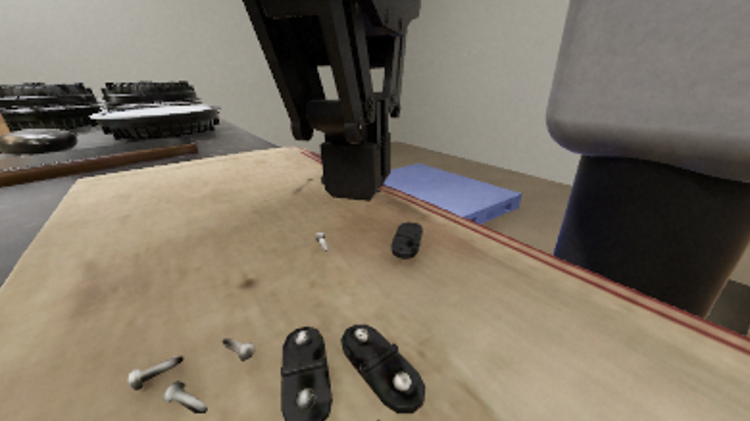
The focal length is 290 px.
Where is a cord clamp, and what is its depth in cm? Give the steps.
Position in the image: (300, 377)
Edges: (280, 380), (330, 380)
Span in the image = 330 - 280 = 50 px
Real span ≈ 1.0 cm
Distance = focal length * real span / span in the image = 290 * 1.0 / 50 = 5.8 cm
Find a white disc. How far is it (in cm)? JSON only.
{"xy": [125, 122], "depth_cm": 32.1}
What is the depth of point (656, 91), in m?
0.200
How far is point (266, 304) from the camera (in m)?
0.084
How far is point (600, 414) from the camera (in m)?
0.054
